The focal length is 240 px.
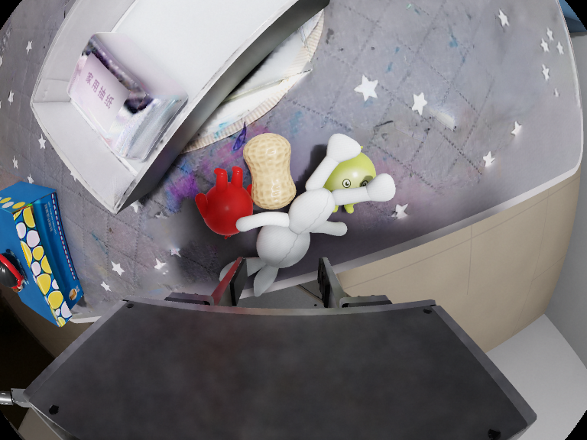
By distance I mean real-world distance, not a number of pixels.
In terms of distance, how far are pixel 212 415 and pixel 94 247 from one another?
0.370 m

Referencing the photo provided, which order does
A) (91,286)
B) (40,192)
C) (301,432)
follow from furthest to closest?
(91,286) → (40,192) → (301,432)

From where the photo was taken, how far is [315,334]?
0.285ft

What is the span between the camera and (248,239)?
27.2 centimetres

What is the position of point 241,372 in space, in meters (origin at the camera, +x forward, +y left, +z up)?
(0.066, 0.017, -0.049)

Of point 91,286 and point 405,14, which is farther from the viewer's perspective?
point 91,286

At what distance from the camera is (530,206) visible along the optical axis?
1.017m

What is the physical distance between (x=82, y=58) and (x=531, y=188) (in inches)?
22.80

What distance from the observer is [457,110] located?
20.5 cm

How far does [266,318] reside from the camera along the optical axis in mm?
98

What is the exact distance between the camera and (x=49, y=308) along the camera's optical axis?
22.6 centimetres

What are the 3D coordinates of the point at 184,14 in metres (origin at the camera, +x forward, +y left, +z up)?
(0.164, 0.111, 0.208)

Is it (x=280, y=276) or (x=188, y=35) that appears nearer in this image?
(x=188, y=35)

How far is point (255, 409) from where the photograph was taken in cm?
5.2

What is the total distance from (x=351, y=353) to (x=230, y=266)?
0.212 metres

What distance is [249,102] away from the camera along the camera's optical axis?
0.211 m

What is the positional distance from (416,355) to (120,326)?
12.0 cm
